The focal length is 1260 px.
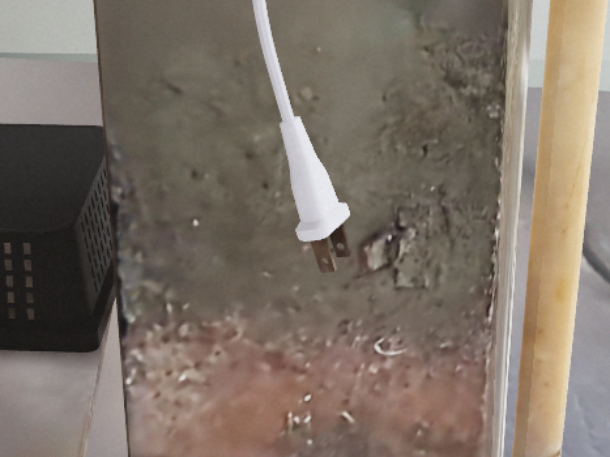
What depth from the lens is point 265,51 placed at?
1.428 ft

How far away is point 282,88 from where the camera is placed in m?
0.440

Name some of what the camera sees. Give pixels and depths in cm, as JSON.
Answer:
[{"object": "black crate", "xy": [50, 171], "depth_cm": 118.8}, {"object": "white power plug", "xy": [311, 189], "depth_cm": 44.7}]

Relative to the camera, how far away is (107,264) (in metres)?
1.193

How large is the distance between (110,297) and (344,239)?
71.8 centimetres

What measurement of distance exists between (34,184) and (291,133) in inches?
29.83

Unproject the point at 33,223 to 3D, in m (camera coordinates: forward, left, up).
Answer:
(1.085, 0.236, 0.004)

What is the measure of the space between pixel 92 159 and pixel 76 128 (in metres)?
0.087

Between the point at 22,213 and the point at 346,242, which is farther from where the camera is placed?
the point at 22,213

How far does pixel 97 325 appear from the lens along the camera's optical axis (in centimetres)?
109.7

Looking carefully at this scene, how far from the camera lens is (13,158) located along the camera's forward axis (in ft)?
3.986

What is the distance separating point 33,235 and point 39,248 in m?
0.013

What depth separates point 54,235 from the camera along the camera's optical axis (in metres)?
1.069

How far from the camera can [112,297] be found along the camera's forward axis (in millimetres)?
1168

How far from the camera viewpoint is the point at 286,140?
1.461ft

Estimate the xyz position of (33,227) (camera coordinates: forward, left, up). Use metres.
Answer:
(1.078, 0.235, 0.001)

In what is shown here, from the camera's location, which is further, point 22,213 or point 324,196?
point 22,213
